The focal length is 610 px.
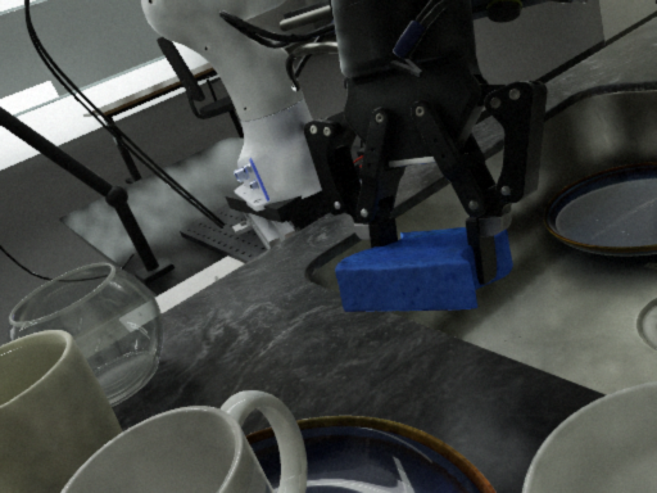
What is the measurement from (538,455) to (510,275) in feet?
1.72

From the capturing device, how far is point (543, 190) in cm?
83.7

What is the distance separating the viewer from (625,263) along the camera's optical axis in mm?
701

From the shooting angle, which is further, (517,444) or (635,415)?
(517,444)

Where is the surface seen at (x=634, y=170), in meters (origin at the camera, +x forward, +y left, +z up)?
(0.828, -0.419, 0.104)

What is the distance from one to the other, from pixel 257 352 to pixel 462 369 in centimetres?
18.2

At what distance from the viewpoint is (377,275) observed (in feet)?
1.01

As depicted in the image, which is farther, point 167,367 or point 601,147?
point 601,147

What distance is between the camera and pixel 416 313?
2.372 ft

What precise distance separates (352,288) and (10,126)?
857mm

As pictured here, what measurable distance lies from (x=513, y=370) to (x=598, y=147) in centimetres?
59.8

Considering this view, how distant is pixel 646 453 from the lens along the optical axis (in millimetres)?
270

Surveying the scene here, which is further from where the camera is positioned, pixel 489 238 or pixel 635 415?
pixel 489 238

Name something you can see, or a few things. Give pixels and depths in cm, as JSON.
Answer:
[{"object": "blue sponge", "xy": [362, 277], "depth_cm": 31.2}]

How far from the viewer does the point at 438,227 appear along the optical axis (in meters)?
0.74

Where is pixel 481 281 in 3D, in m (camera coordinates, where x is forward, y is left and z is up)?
(0.329, -0.083, -0.019)

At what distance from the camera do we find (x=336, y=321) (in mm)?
506

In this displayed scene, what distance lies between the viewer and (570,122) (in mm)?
850
